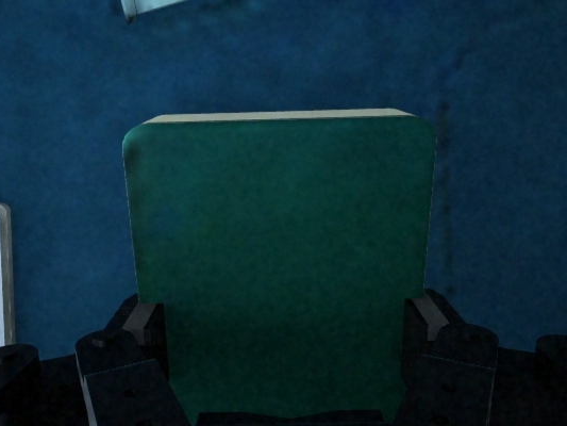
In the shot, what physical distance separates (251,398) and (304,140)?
0.232 feet

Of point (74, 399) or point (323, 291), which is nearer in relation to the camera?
point (74, 399)

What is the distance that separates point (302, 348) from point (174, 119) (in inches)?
2.64

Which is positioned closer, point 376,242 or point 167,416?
point 167,416

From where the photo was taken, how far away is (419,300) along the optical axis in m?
0.13

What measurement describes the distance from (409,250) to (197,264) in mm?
53

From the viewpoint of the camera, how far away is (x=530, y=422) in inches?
4.07

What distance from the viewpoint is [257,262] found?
0.417 ft

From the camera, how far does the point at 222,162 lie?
120 millimetres

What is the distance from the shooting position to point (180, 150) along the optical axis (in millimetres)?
119

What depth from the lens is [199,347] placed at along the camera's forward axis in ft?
0.44

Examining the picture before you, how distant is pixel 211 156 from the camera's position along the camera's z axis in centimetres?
12.0

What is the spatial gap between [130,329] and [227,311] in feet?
0.08

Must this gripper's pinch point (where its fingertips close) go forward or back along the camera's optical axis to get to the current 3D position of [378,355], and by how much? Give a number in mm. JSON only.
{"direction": "back", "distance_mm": 18}

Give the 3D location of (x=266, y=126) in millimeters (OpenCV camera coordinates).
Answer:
(-4, -20, 118)

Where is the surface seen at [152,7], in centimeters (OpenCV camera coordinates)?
(-4.0, -6.2, 15.5)

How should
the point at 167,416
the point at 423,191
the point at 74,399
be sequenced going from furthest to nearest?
the point at 423,191 > the point at 74,399 > the point at 167,416

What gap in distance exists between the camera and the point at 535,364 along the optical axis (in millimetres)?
105

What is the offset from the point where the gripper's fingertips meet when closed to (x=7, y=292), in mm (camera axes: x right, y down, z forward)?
(-95, -1, 23)

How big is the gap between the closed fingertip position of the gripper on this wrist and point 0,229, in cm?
9.9

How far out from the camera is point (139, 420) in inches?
2.92

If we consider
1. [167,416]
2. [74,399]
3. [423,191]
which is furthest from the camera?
[423,191]

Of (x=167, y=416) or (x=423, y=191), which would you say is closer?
(x=167, y=416)

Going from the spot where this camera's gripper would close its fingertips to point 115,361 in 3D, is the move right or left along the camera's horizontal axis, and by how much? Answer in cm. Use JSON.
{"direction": "left", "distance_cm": 3.3}

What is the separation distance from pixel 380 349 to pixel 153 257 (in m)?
0.06

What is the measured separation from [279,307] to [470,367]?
54 millimetres

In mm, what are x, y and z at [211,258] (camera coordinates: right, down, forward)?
(-18, 11, 127)
